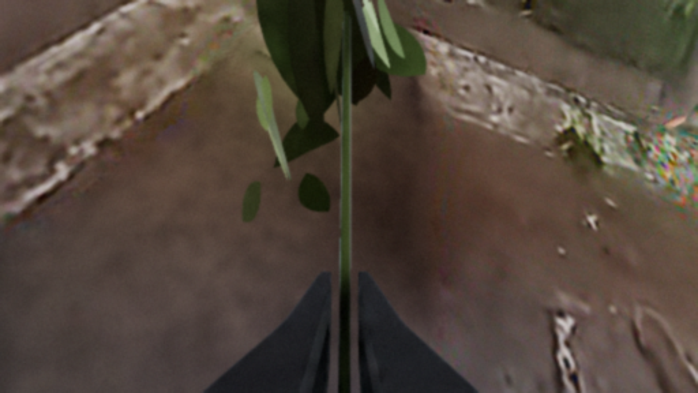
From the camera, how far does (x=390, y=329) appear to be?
73 millimetres

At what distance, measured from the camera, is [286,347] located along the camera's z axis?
0.066 meters

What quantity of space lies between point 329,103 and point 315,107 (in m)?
0.027

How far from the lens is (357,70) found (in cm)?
15.9

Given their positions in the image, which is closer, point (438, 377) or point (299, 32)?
point (438, 377)

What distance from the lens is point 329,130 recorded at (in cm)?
15.6

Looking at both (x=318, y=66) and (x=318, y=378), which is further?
(x=318, y=66)

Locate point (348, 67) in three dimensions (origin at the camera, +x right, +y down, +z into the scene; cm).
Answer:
(0.0, -4.9, 14.0)

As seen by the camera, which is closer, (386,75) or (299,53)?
(299,53)

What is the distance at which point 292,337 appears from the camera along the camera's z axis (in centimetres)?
7.0

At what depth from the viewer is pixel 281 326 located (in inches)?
2.92

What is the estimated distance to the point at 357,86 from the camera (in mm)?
158

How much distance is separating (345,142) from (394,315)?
2.55 inches

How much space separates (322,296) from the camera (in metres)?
0.089

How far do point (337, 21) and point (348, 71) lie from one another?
2.7 centimetres

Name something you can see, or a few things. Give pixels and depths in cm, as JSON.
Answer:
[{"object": "green leafy branch", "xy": [319, 40], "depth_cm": 16.5}]

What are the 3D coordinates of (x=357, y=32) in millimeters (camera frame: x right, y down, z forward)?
(4, -69, 155)
